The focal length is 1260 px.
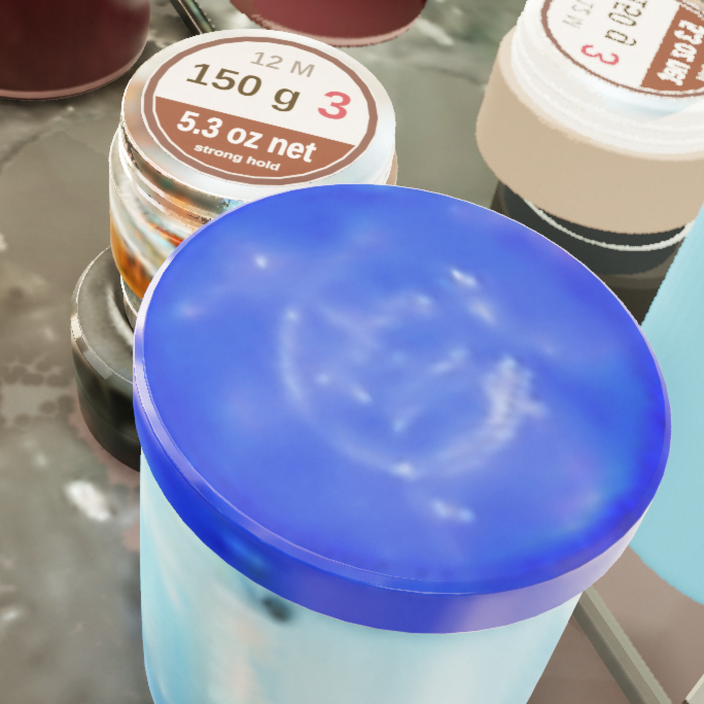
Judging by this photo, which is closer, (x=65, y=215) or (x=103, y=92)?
(x=65, y=215)

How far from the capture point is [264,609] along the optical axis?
248 millimetres

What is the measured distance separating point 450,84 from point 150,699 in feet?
0.64

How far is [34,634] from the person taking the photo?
35.5cm

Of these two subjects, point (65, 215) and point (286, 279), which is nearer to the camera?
point (286, 279)

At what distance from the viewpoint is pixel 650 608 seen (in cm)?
34.9

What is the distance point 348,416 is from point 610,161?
11.0cm

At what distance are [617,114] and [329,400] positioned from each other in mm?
112

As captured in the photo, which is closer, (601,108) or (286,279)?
(286,279)

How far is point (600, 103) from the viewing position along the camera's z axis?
0.31 metres

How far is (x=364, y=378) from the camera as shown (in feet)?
0.85

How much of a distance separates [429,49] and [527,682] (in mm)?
190

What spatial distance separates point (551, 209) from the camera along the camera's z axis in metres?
0.34

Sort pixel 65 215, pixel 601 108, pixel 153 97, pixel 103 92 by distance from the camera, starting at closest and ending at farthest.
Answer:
pixel 601 108 < pixel 153 97 < pixel 65 215 < pixel 103 92

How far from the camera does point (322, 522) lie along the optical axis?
0.23m

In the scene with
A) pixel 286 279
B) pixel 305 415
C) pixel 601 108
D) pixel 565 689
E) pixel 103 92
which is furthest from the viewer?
pixel 103 92

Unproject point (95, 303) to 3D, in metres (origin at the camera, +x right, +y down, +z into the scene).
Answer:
(-0.078, -0.015, 0.381)

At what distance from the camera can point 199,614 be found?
0.27 metres

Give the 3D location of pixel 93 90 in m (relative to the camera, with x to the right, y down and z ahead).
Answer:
(-0.105, -0.106, 0.509)

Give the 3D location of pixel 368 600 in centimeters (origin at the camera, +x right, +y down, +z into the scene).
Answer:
(0.3, 4.6, 23.2)

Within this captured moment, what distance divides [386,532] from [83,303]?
0.18m

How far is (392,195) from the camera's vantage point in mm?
296

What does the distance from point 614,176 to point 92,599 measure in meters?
0.19
